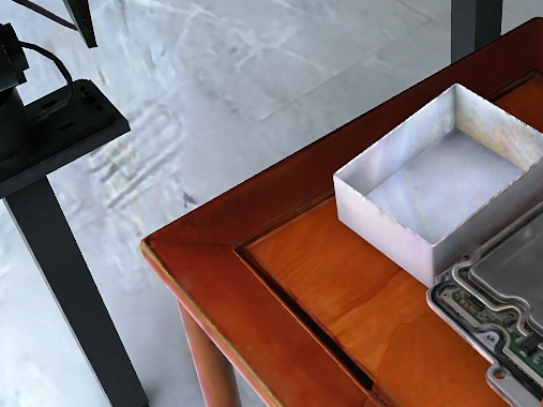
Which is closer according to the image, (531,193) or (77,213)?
(531,193)

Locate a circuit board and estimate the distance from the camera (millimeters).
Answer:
(465, 307), 617 millimeters

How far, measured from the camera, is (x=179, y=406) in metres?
1.12

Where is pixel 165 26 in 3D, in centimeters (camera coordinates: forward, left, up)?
(170.2, 19.8, 33.0)

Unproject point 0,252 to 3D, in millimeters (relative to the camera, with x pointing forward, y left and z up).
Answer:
(1356, 403, -73)

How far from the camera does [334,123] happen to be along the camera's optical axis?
4.745 feet

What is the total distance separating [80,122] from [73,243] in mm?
141

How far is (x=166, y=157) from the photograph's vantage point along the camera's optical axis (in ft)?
4.75

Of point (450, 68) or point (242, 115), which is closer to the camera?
point (450, 68)

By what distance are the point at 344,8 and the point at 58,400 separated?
0.89 metres

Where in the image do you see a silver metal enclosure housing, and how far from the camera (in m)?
(483, 340), 0.596 m

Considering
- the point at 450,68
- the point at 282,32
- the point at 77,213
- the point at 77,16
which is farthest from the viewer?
the point at 282,32

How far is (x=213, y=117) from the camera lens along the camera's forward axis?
59.05 inches

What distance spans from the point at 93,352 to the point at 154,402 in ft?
0.52

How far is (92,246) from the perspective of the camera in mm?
1336

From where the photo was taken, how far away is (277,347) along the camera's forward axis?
64.4 centimetres

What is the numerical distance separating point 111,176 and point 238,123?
22.0cm

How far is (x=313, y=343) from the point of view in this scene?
64.3 centimetres

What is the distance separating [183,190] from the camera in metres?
1.39
